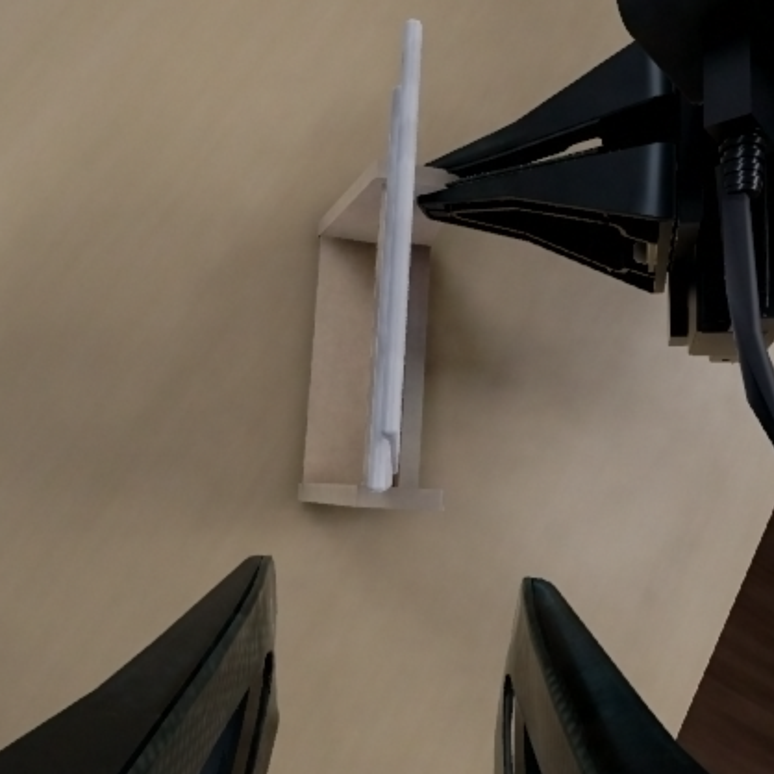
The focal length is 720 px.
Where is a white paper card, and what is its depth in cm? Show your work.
Location: (389, 393)
Opposite edges: (381, 490), (411, 18)
Size in the image = √((411 - 381)² + (490 - 18)²) = 473 px
True size ≈ 8.9 cm
Depth = focal length · true size / size in the image = 720 · 8.9 / 473 = 13.5 cm
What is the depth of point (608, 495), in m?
0.290
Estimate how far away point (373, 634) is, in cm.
25.9
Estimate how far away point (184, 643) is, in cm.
7.2
